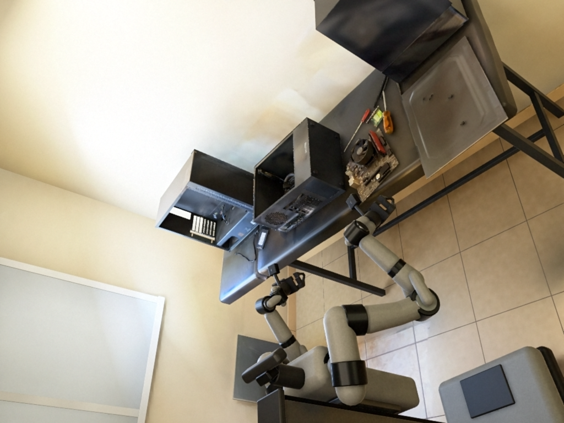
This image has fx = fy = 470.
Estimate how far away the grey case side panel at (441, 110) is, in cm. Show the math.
True size ≈ 30.6 cm
Opposite edges: (412, 133), (486, 77)
Apparent size = sqrt((486 - 412)^2 + (133 - 77)^2) = 93 px
Depth = focal length * true size / apparent size = 470 * 30.6 / 93 = 154.6 cm
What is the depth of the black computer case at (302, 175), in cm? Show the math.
True size ≈ 53.0 cm
Opposite edges: (253, 222), (340, 140)
Apparent size = sqrt((340 - 253)^2 + (222 - 140)^2) = 120 px
Depth = focal length * true size / apparent size = 470 * 53.0 / 120 = 207.6 cm
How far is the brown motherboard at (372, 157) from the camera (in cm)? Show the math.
True size ≈ 21.5 cm
Opposite edges: (349, 183), (387, 142)
Apparent size = sqrt((387 - 349)^2 + (183 - 142)^2) = 56 px
Depth = focal length * true size / apparent size = 470 * 21.5 / 56 = 180.4 cm
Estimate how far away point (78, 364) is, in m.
2.464
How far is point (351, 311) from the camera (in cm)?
129.2
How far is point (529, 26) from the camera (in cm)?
192.0
